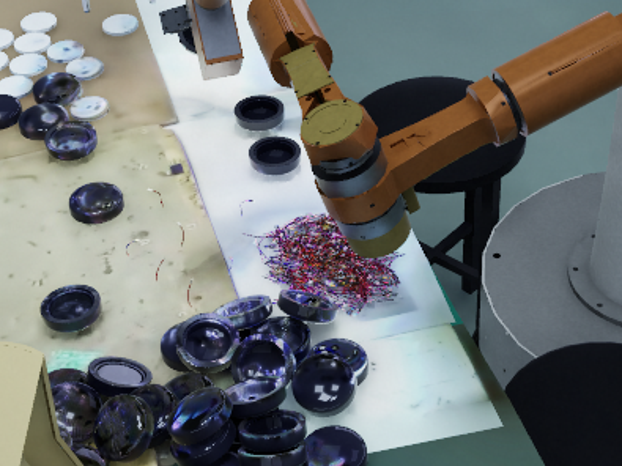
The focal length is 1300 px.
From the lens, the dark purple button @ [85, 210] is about 1.51 meters away.
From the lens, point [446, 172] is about 2.04 meters away.
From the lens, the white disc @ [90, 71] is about 1.75 meters away.
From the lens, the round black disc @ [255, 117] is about 1.66 meters away.
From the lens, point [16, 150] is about 1.63 meters away.
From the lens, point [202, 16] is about 1.47 meters away.
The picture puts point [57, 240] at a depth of 1.50 meters.
